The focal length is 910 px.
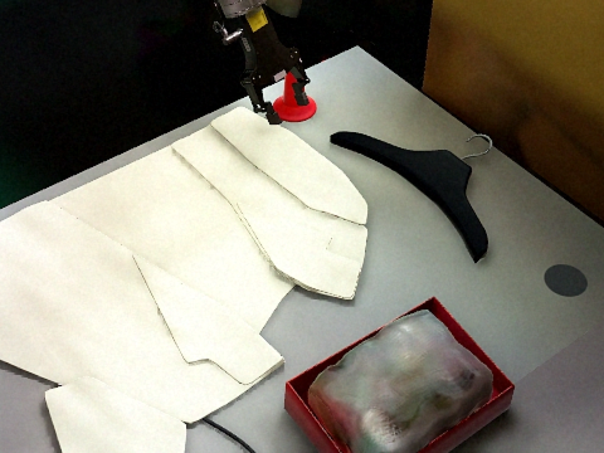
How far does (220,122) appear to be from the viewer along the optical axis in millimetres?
1339

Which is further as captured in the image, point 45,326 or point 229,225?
point 229,225

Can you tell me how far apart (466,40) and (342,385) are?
0.590 m

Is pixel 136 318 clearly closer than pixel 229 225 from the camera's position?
Yes

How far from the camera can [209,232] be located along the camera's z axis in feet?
3.942

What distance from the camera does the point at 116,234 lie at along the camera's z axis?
47.17 inches

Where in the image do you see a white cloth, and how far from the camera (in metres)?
[171,349], 1.062 metres

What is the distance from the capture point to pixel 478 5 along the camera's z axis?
4.116ft

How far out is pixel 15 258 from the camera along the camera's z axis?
1.159 metres

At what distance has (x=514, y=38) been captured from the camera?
1.228 m

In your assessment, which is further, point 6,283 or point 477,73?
point 477,73

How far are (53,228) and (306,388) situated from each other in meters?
0.419

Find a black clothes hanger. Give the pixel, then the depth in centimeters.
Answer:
[439,181], 125.3 centimeters

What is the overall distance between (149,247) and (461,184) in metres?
0.433

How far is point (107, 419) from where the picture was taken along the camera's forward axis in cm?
99.6

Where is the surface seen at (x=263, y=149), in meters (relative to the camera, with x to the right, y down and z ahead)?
(-0.055, -0.111, 1.298)

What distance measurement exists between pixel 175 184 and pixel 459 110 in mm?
454

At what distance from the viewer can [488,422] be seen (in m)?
1.002

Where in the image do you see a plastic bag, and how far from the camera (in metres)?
(379, 412), 0.933 metres

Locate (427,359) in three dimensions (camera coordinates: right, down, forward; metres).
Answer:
(0.135, 0.143, 0.977)
